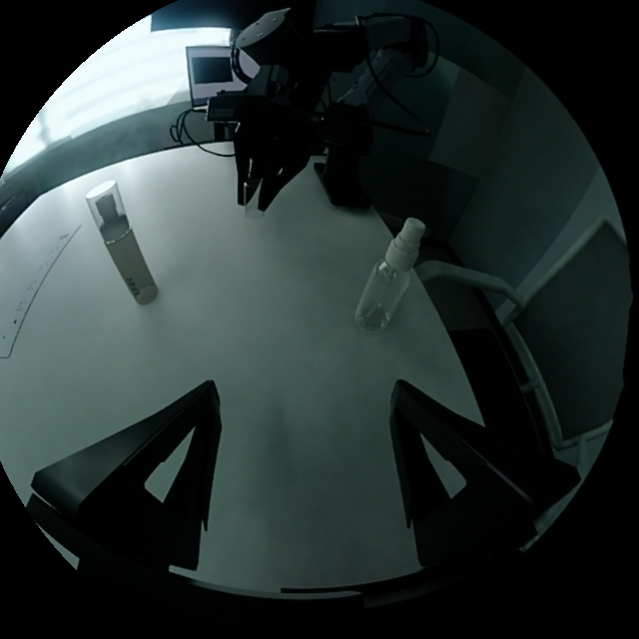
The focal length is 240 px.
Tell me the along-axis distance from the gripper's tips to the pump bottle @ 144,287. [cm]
That'd be 11.9 centimetres.

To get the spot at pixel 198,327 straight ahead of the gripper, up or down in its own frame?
To aim directly at the spot at pixel 198,327, the end effector must shift, in its own frame, down.

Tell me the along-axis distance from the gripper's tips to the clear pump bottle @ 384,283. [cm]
That'd be 9.1 centimetres.

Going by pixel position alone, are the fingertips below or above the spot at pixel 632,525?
In the photo, the fingertips are above the spot at pixel 632,525.

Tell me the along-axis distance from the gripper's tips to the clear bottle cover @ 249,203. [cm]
That'd be 19.6 centimetres.

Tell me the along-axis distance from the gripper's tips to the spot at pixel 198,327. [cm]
That'd be 10.8 centimetres.

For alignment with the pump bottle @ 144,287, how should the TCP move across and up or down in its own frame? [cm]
The gripper should go 15.6 centimetres to the left and 1.3 centimetres up.

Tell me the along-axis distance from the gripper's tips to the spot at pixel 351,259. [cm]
That'd be 21.2 centimetres.

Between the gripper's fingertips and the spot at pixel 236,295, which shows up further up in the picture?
The spot at pixel 236,295 is further up in the picture.

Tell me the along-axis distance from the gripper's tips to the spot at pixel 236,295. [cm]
That'd be 14.6 centimetres.

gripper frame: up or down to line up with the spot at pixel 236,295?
To aim directly at the spot at pixel 236,295, the end effector must shift, in its own frame, down.

